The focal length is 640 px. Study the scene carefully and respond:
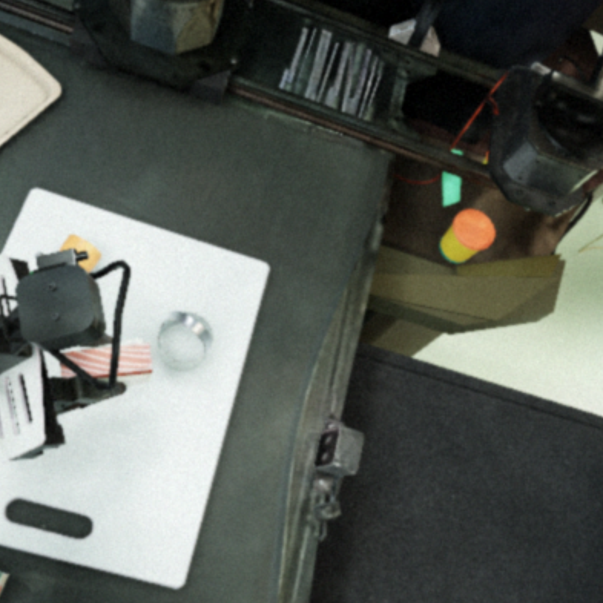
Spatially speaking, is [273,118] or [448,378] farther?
[448,378]

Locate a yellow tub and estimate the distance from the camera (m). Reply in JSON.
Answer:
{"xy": [453, 246], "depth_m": 0.992}

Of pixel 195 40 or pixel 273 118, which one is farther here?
pixel 273 118

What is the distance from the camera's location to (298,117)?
2.795 ft

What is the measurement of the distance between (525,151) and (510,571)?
0.543 m

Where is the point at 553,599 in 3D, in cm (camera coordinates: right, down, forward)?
(33.1, 39.1, 82.8)

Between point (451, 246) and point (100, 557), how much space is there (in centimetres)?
67.0

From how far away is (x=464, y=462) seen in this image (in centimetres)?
87.2

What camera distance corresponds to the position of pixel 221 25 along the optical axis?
818mm

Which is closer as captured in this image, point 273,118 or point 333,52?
point 273,118

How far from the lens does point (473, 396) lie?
91.9 cm

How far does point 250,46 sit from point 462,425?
1.941 feet

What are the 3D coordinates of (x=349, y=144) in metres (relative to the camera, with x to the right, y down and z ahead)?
(0.062, -0.204, 0.858)

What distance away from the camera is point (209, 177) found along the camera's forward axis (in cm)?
78.3

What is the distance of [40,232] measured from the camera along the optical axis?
0.695 m

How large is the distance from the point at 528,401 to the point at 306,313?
0.403 metres

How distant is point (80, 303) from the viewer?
40.5 centimetres

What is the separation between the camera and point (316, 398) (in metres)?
0.709
